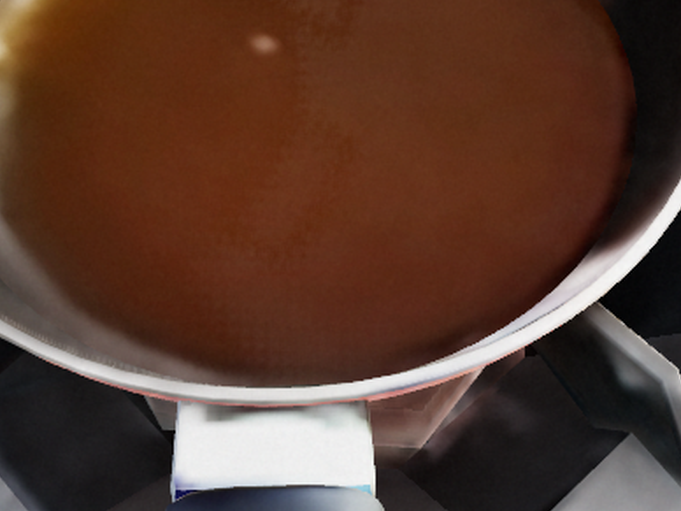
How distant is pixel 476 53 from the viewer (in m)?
0.251

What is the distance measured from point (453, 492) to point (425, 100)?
0.099 m

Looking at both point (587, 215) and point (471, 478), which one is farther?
point (471, 478)

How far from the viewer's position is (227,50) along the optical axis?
0.831 ft

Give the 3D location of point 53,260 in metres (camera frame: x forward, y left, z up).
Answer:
(0.220, 0.060, -0.001)

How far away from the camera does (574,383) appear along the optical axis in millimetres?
252

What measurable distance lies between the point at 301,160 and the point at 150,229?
3.7 cm

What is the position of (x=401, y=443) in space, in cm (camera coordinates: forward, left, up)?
(26.6, -1.5, -4.7)

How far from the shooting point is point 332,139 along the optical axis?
237 mm

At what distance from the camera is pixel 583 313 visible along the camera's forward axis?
0.768 feet

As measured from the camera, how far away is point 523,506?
24.3 centimetres

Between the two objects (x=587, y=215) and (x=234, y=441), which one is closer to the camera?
(x=234, y=441)

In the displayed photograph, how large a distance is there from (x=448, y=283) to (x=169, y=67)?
0.287ft

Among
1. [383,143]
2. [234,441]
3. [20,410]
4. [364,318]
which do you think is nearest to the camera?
[234,441]

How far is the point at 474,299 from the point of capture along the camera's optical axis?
21.3cm

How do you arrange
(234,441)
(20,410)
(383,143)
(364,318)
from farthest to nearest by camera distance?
(20,410) > (383,143) > (364,318) > (234,441)

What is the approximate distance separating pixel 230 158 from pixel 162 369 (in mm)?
54

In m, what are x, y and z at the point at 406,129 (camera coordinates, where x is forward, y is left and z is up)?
(0.239, -0.015, 0.028)

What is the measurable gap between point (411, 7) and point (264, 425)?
0.412 feet

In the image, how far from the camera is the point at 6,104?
24.5 cm

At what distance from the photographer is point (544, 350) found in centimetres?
25.4

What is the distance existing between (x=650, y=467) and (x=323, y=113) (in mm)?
110

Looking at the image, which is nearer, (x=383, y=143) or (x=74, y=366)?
(x=74, y=366)
